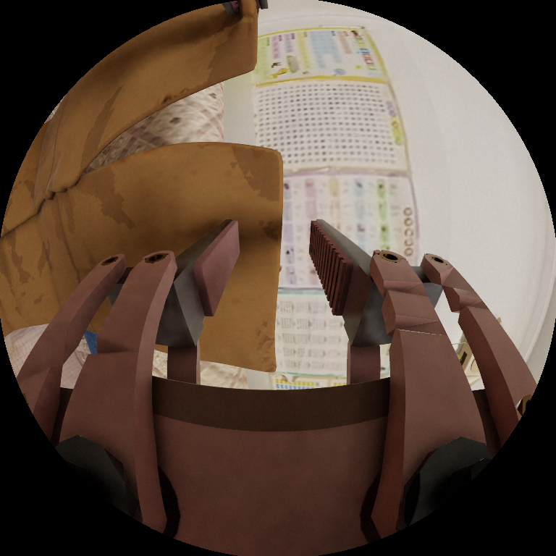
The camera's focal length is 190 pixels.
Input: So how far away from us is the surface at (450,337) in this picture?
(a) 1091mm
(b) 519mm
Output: (b)
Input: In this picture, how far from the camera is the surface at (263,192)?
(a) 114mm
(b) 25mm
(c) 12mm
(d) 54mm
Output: (a)
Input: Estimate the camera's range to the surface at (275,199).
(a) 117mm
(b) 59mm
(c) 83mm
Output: (a)
